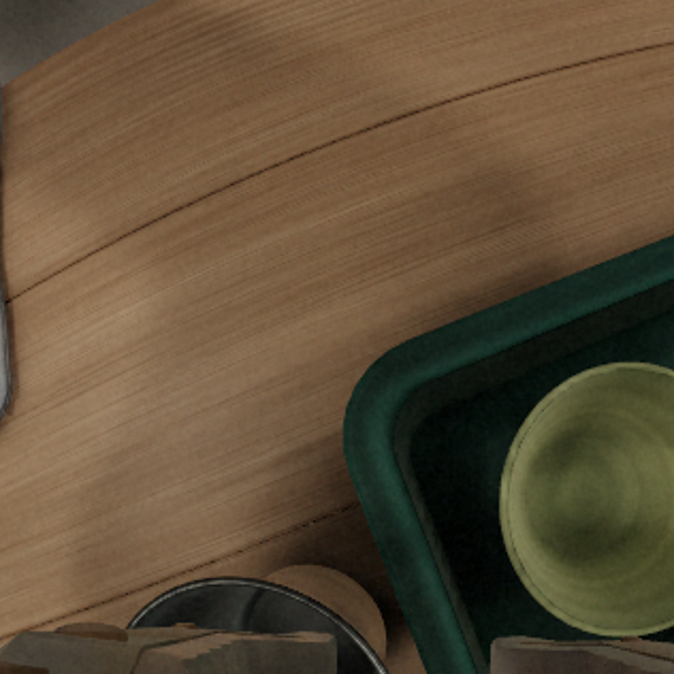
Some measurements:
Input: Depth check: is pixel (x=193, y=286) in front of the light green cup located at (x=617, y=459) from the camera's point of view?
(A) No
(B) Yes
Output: A
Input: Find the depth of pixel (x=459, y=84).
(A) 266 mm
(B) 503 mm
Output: A
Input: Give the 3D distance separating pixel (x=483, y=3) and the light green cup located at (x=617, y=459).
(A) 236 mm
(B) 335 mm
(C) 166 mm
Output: A
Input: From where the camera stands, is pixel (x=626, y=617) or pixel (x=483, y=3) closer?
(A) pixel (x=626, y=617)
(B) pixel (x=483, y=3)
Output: A
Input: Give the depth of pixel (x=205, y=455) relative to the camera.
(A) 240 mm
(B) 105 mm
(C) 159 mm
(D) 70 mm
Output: A
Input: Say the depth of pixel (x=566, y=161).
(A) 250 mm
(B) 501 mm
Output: A
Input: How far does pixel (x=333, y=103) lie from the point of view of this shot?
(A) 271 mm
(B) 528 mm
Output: A
